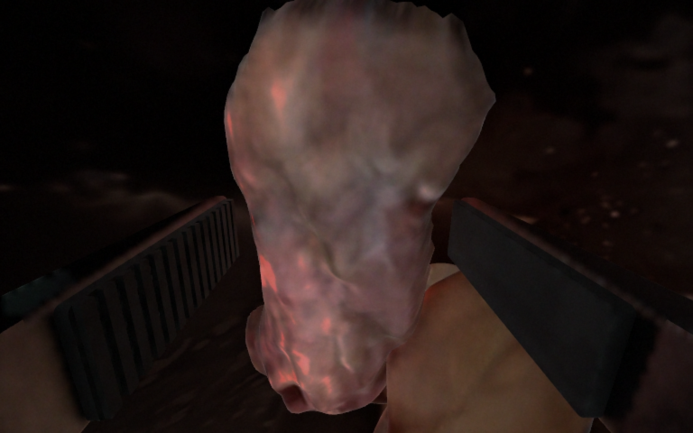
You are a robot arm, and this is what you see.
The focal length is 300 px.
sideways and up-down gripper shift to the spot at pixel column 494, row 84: 2 inches to the right, 2 inches up
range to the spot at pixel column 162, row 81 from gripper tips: 3 inches
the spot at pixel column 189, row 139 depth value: 5 inches
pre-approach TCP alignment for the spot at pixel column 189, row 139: 3 inches to the left, 1 inch up
